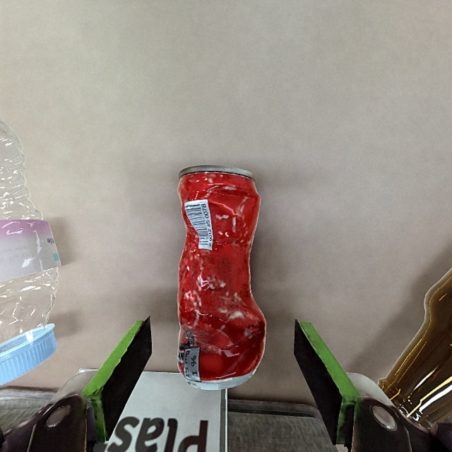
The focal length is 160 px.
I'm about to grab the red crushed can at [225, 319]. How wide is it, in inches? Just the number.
1.8
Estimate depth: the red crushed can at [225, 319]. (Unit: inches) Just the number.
3.4
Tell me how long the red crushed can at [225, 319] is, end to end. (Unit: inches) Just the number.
4.5
